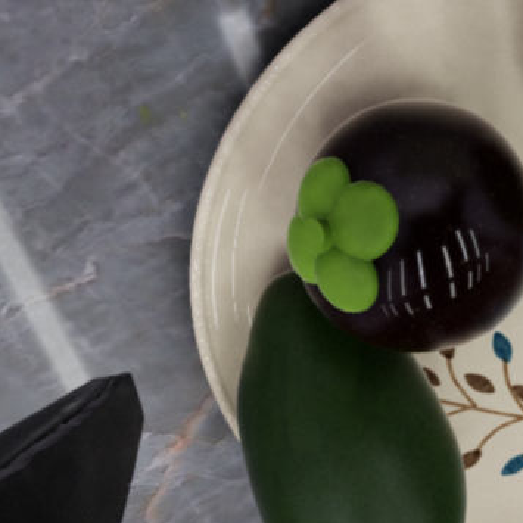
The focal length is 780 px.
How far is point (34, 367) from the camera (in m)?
0.254
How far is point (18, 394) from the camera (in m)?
0.257
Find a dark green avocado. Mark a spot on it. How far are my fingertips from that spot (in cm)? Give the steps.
Where the fingertips would meet: at (418, 366), depth ≈ 11.1 cm
Dark green avocado: at (349, 506), depth ≈ 19.2 cm
Forward = object depth − fingertip depth = 19.2 − 11.1 = 8.1 cm
Right of the fingertips ≈ -1.1 cm
Down from the fingertips ≈ 5.1 cm
Distance = √(forward² + right² + down²) = √(8.1² + (-1.1)² + 5.1²) = 9.6 cm
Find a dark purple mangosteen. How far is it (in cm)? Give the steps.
Position in the image: (366, 242)
Edges: (384, 348), (451, 103)
Apparent span = √((451 − 384)² + (348 − 103)²) = 254 px
True span ≈ 6.0 cm
Depth = focal length × true span / apparent span = 780 × 6.0 / 254 = 18.4 cm
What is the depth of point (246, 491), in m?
0.269
